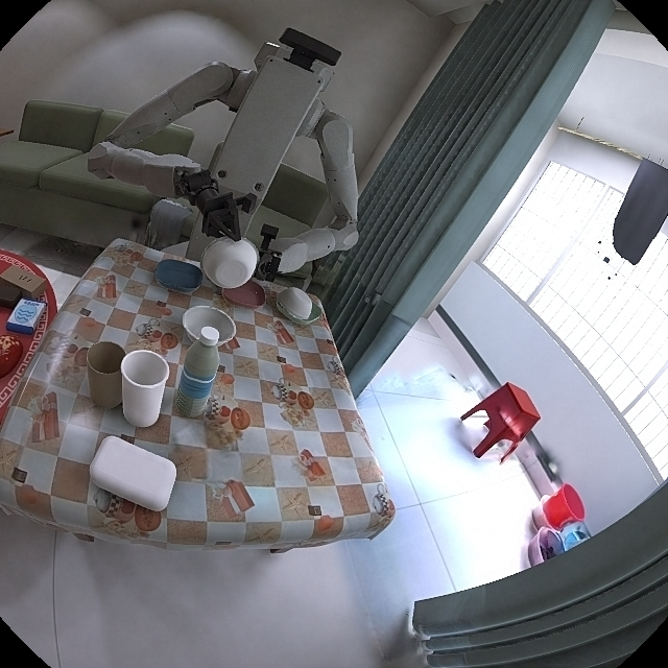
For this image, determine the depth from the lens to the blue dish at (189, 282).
81.6cm or so.
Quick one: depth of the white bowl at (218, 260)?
57.5cm or so.
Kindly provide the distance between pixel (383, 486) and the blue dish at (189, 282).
Roughly 75.9cm in a straight line.
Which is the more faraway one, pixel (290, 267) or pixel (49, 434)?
That's pixel (290, 267).
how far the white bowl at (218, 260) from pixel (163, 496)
It comes to 44.9cm.
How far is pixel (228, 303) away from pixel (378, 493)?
About 64.9cm.
